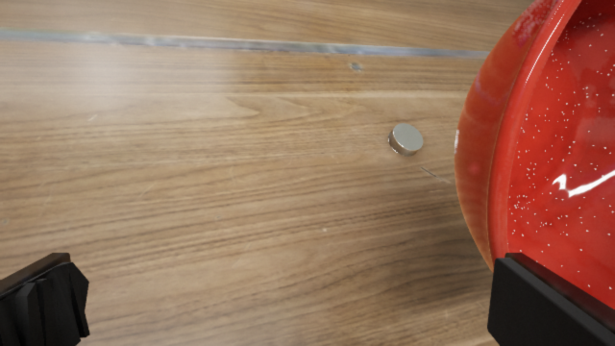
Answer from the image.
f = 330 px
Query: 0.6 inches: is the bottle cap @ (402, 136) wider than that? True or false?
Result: true
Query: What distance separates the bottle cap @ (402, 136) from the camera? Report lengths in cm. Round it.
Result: 37 centimetres
